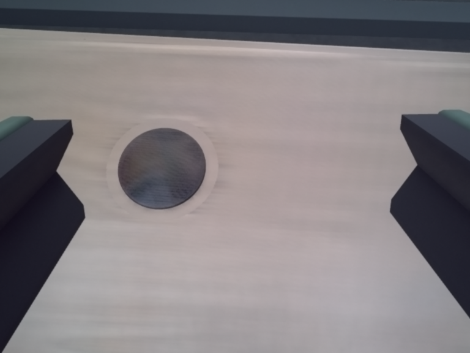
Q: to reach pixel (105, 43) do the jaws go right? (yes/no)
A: No.
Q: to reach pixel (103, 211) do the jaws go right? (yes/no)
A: No.
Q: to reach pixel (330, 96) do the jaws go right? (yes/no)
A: Yes.
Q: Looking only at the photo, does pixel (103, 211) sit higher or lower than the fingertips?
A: Lower.
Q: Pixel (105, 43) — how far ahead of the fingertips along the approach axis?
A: Roughly 19.5 cm.
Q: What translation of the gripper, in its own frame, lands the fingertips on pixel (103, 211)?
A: 6.6 cm left, 7.2 cm down and 12.0 cm forward.
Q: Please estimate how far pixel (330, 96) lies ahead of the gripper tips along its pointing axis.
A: Roughly 16.4 cm.
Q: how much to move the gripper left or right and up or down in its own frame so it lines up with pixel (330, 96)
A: 5.7 cm right and 2.2 cm down.
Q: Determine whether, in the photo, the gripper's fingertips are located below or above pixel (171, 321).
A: Above.
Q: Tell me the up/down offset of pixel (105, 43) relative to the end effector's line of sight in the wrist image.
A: 0.4 cm up.
